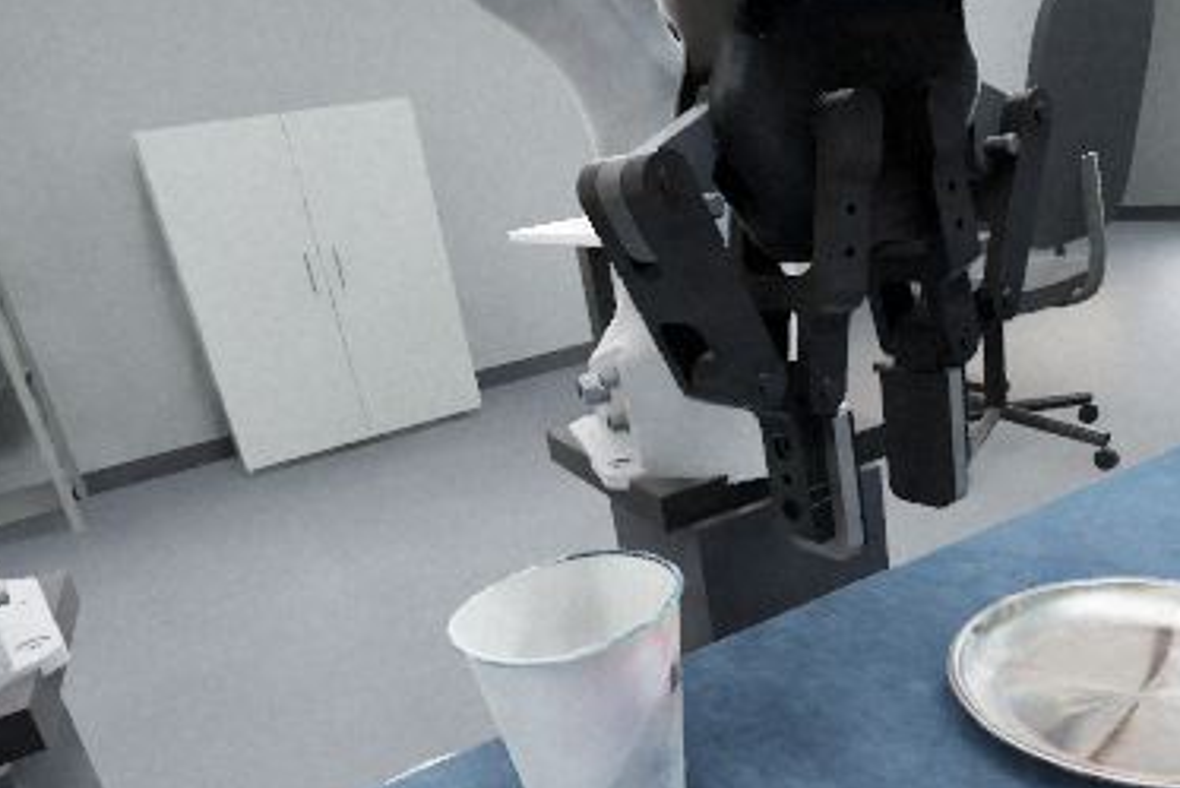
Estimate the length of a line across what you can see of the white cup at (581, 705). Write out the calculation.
Real size ~ 6.3 cm
Opposite edges: (490, 707), (682, 704)
Apparent size = sqrt((682 - 490)**2 + (707 - 704)**2) = 192 px
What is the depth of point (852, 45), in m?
0.205
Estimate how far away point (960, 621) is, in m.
0.427
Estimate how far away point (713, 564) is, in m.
0.587
